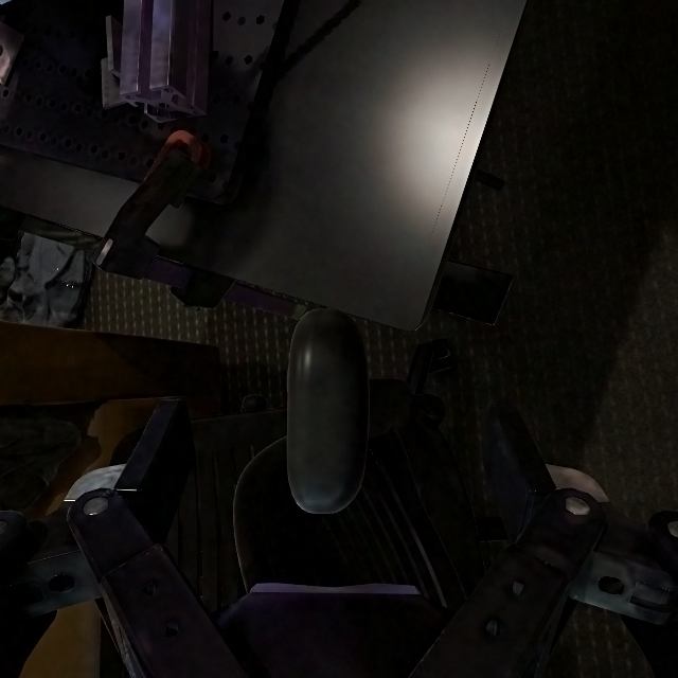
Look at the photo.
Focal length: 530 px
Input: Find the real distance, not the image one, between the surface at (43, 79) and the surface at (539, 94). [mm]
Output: 892 millimeters.
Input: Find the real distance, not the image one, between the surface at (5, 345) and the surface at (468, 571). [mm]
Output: 582 millimeters.
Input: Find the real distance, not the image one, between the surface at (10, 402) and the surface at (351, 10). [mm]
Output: 580 millimeters.
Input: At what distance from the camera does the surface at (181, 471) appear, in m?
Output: 0.146 meters.
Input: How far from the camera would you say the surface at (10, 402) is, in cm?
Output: 63.5 centimeters.
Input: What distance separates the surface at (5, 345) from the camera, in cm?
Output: 62.9 centimeters.
